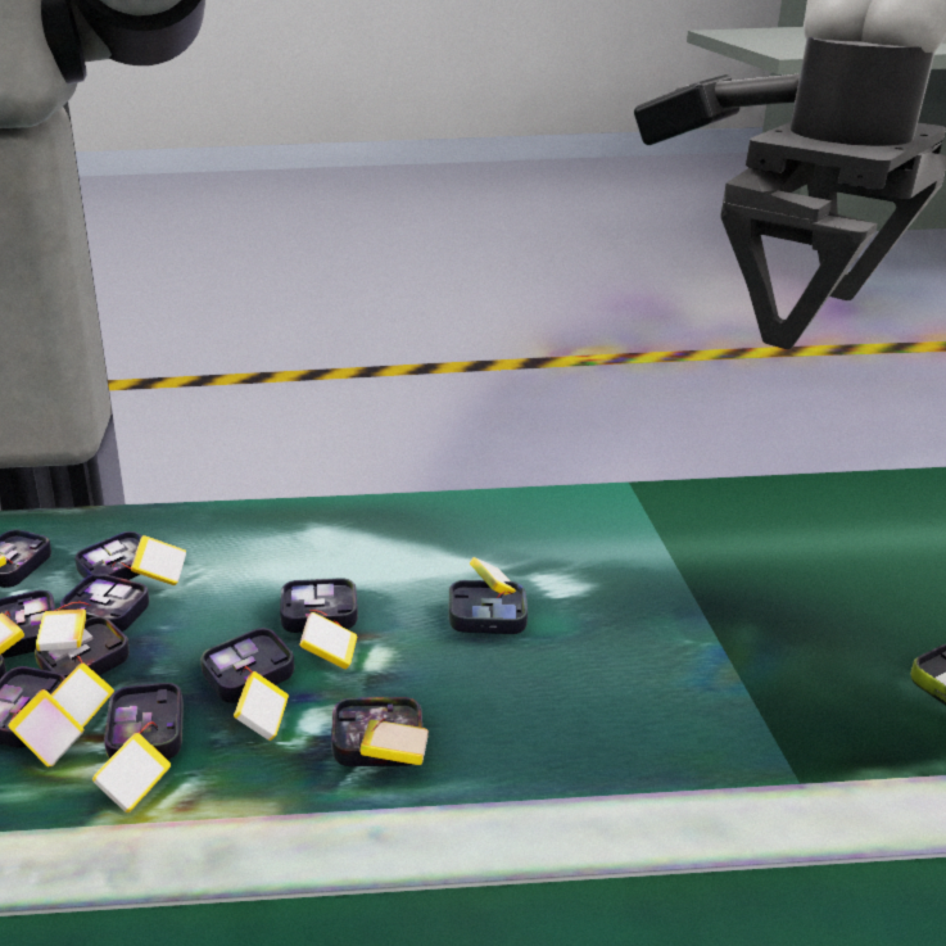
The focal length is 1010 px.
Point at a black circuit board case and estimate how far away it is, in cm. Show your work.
Location: (399, 734)
Opposite edges: (331, 731), (427, 731)
Apparent size = 427 - 331 = 96 px
Physical size ≈ 5.3 cm
Distance from the camera = focal length · physical size / apparent size = 1010 · 5.3 / 96 = 55.8 cm
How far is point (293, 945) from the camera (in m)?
0.459
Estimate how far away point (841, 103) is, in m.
0.477
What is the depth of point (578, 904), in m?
0.474
